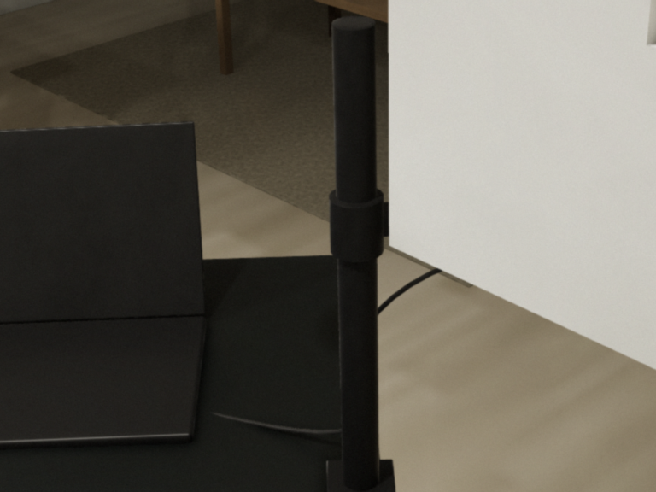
I want the one farther from the camera, the point at (151, 459) or the point at (427, 132). The point at (151, 459).
Let me know the depth of the point at (621, 180). (in cm) About 22 centimeters.
does the point at (568, 229) exceed 50 centimeters in distance from the camera
(Y/N) N.
Range to the point at (72, 374)? (in cm) About 134 centimeters.
Distance of the point at (361, 83) from the lens? (in cm) About 98 centimeters.
Can you measure the point at (238, 388) to the point at (72, 374)? (in cm) About 17 centimeters.
